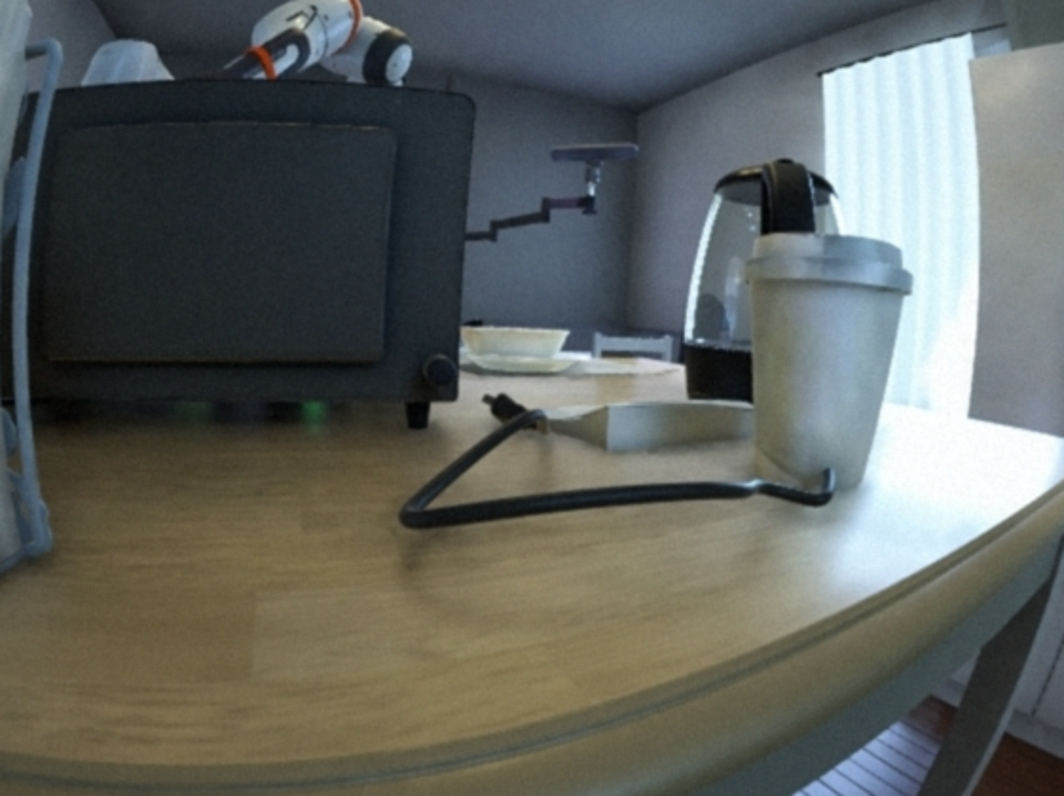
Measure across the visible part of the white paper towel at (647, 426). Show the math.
True size ≈ 2.7 cm
Edge pixels: (646, 401), (649, 447)
Size in the image = √((649 - 646)² + (447 - 401)²) = 46 px
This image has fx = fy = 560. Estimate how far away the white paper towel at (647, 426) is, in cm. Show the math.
Distance from the camera = focal length · true size / size in the image = 560 · 2.7 / 46 = 32.9 cm
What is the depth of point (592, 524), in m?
0.202
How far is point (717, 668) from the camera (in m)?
0.114
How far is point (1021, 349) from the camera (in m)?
1.067
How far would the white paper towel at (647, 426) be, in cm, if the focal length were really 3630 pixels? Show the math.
Distance from the camera = focal length · true size / size in the image = 3630 · 2.7 / 46 = 213.1 cm
